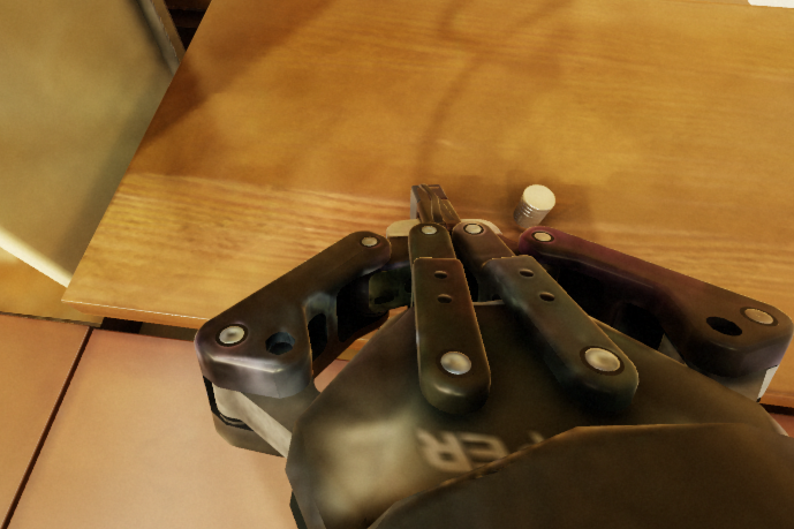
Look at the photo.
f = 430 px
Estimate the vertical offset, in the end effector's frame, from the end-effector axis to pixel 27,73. 5.0 cm up
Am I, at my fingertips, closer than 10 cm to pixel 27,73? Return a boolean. false
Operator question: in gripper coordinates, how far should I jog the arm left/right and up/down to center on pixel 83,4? 14.6 cm to the left, 7.4 cm up
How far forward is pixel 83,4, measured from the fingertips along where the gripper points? 6.1 cm
